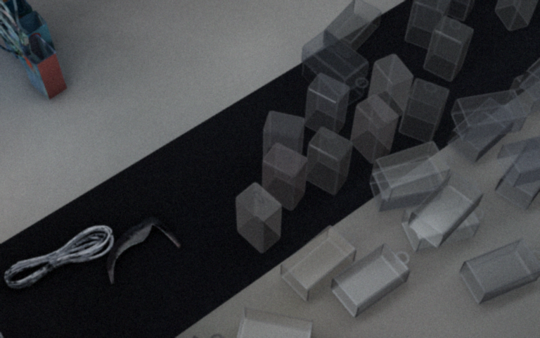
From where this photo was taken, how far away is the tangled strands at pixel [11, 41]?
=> ~36.3 in
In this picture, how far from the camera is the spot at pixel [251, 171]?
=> ~36.7 in
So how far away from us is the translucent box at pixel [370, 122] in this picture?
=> ~35.0 in
